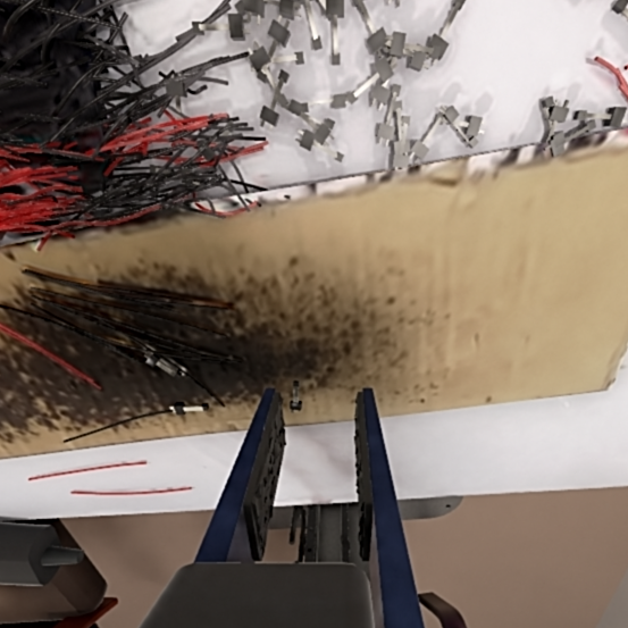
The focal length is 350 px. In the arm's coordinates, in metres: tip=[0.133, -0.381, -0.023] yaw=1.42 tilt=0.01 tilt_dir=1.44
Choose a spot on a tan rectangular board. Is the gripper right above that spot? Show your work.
Tan rectangular board: pixel (415, 329)
Spot straight below the gripper: (323, 366)
Gap right in the image ≈ 0.044 m
Gap up in the image ≈ 0.020 m
Image right, in the arm's axes = (cos(yaw), sin(yaw)) = (cos(1.42), sin(1.42)) = (0.150, 0.989)
Image up, in the arm's axes = (-sin(yaw), cos(yaw)) = (-0.989, 0.150)
Move = gap right × image right + gap up × image up = 0.044 × (0.150, 0.989) + 0.020 × (-0.989, 0.150) = (-0.013, 0.047) m
Goal = tip + move = (0.133, -0.381) + (-0.013, 0.047) = (0.120, -0.334) m
Distance to move = √((-0.013)² + 0.047²) = 0.049 m
Lined up (within 0.02 m)? 0.049 ≥ 0.02, so no
